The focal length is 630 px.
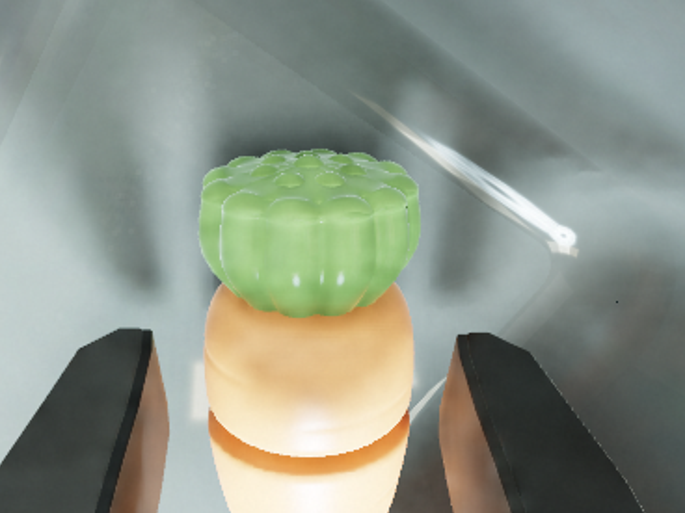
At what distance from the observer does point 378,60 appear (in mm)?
105

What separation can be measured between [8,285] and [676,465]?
0.125m

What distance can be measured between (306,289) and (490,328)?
0.193ft

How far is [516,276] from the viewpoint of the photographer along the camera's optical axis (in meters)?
0.127

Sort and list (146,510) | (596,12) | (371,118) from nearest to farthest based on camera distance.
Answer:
(596,12), (146,510), (371,118)

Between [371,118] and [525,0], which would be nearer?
[525,0]

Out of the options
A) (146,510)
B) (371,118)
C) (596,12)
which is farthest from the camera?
(371,118)

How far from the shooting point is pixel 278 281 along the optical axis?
0.279 feet

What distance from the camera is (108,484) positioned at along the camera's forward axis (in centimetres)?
7.7

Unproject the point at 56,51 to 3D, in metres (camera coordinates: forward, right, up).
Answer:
(0.104, -0.048, 0.034)

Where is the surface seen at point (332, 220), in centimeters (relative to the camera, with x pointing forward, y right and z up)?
(8.3, -0.1, 0.5)

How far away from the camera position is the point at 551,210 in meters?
0.120

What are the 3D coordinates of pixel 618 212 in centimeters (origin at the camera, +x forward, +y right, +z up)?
(11.5, 4.8, 0.7)

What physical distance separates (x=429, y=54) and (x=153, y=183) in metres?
0.053

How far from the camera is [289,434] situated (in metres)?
0.094

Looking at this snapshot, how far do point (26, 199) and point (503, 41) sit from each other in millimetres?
86

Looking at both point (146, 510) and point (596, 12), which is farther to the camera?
point (146, 510)

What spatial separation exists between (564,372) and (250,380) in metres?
0.068

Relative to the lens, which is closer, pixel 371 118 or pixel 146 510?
pixel 146 510

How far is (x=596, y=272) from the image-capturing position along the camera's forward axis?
0.125 metres

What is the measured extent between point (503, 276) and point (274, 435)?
0.190ft

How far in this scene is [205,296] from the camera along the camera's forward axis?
124 mm

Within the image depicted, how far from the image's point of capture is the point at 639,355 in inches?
4.71
